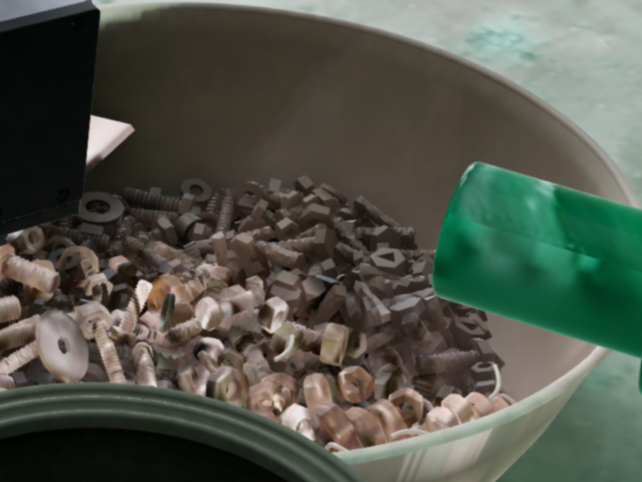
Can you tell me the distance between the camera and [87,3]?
95.1cm

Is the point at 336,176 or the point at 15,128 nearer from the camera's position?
the point at 15,128

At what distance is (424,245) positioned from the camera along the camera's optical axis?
126.1cm

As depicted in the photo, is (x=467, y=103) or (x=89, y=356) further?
(x=467, y=103)

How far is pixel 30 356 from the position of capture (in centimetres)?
114.3

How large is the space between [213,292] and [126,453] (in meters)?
0.293

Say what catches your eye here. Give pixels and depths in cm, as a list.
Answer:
- nut (275,317): 114.9 cm

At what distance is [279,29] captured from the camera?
1.268 m

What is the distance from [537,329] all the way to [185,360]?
15.1 centimetres

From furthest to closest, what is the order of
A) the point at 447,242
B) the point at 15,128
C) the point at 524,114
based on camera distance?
1. the point at 524,114
2. the point at 15,128
3. the point at 447,242

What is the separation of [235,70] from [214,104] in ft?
0.060

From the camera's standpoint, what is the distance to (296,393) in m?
1.117

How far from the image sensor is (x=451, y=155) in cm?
125.7

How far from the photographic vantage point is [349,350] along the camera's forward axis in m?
1.175

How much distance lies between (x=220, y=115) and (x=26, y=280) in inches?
6.02

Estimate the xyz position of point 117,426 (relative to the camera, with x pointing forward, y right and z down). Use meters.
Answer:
(0.883, -0.062, 0.057)

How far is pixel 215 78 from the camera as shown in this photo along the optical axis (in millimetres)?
1278

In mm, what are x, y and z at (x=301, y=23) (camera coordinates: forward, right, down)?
(1267, -9, -95)
